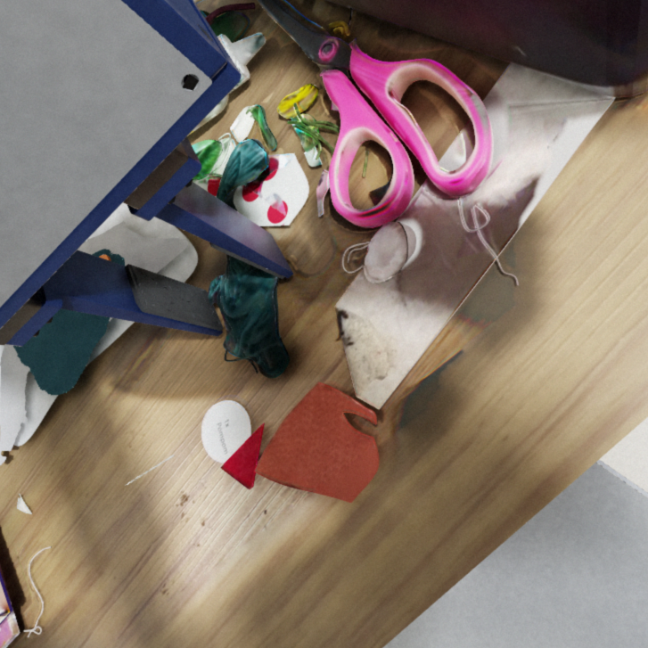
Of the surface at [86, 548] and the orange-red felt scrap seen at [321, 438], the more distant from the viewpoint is the surface at [86, 548].
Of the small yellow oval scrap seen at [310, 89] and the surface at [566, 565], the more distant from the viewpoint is the surface at [566, 565].
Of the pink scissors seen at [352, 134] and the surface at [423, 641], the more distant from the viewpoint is the surface at [423, 641].
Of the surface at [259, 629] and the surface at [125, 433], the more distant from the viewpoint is the surface at [125, 433].
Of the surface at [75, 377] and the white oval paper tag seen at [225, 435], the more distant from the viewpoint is the surface at [75, 377].
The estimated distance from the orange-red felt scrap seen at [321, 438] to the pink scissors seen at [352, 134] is 0.137 m.
